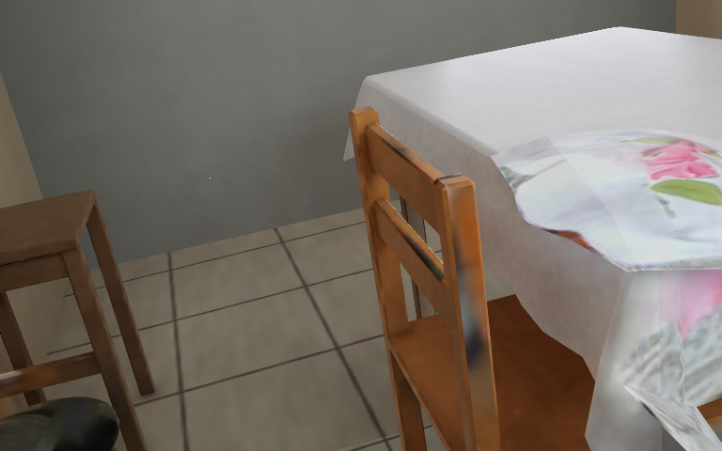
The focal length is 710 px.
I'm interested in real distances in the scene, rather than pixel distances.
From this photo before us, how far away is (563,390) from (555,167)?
0.315 metres

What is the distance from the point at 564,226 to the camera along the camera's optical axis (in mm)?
717

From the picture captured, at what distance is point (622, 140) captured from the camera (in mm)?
843

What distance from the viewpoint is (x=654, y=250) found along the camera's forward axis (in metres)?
0.635

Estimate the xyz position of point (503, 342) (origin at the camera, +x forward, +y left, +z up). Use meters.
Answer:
(1.086, -0.218, -0.179)

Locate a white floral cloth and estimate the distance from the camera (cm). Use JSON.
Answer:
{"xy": [627, 211], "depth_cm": 68.2}

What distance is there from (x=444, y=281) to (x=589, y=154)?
0.769 feet

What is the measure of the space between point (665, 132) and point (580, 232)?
0.844 feet

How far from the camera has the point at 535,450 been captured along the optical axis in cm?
85.8

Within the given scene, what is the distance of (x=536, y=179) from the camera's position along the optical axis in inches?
33.19

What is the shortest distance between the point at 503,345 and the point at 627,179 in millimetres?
417

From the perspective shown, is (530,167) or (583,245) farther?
(530,167)

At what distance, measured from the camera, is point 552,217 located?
74.5cm

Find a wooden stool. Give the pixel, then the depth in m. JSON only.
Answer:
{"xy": [65, 243], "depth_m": 1.446}

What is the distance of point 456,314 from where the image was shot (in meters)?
0.735

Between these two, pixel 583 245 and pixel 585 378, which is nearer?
pixel 583 245

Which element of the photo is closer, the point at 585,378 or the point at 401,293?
the point at 585,378

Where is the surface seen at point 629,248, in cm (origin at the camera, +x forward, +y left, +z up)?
(64.9, -24.5, -2.1)

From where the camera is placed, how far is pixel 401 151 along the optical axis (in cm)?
87.0
